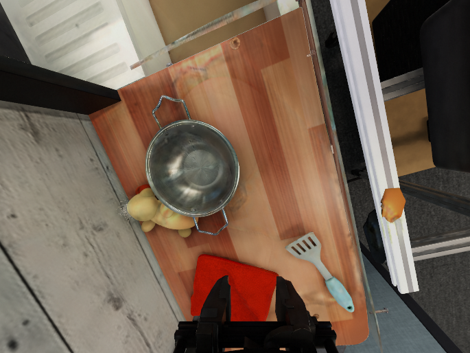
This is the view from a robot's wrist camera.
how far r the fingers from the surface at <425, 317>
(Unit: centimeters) 36.0 centimeters.
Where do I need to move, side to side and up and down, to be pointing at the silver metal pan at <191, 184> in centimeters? 6.8 centimeters to the left, 7.8 centimeters up.
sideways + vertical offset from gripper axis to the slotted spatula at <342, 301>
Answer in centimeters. 11.0 centimeters to the right, 5.9 centimeters down.
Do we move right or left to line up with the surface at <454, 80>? Right.
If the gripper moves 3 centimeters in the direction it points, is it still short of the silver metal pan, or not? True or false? True.
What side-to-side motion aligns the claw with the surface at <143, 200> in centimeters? 11.6 centimeters to the left.
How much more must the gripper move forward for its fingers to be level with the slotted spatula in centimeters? 5.6 centimeters.
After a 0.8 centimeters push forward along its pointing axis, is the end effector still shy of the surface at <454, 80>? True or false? True.
